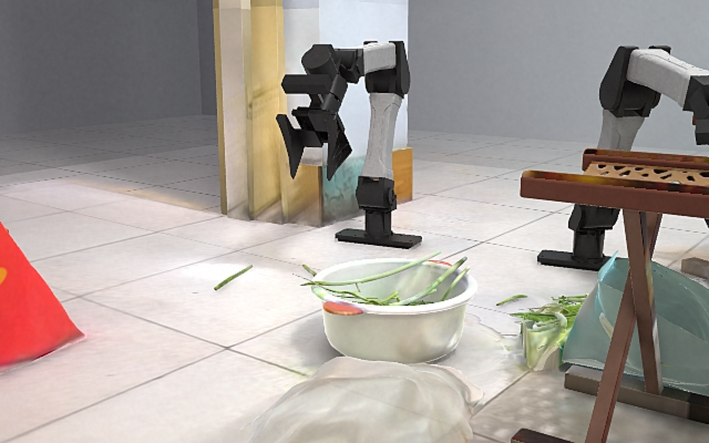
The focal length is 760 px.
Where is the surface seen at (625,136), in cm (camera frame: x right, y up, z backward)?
(50.9, 15.9, -143.5)

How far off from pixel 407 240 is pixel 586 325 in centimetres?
73.5

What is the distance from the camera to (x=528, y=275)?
1.546 metres

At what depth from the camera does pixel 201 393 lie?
102.9cm

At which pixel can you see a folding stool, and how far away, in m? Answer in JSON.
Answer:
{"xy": [644, 192], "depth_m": 0.732}

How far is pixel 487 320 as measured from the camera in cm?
129.5

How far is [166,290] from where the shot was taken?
4.782ft

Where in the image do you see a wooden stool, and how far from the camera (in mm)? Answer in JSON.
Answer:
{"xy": [700, 265], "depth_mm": 1518}

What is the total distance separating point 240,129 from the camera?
1.975m

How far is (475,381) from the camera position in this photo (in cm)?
106.3

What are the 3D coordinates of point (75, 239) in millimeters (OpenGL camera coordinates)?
(-671, -44, -1839)

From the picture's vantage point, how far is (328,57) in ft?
4.667

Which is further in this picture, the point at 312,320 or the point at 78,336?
the point at 312,320

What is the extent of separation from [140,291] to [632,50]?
1.002m

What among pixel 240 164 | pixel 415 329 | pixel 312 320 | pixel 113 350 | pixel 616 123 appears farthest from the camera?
pixel 240 164

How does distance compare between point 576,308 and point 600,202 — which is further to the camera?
point 576,308

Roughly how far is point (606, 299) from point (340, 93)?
0.701m

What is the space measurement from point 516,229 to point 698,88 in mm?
794

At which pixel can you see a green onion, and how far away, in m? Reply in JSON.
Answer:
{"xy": [342, 282], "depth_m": 1.184}

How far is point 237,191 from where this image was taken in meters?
2.024
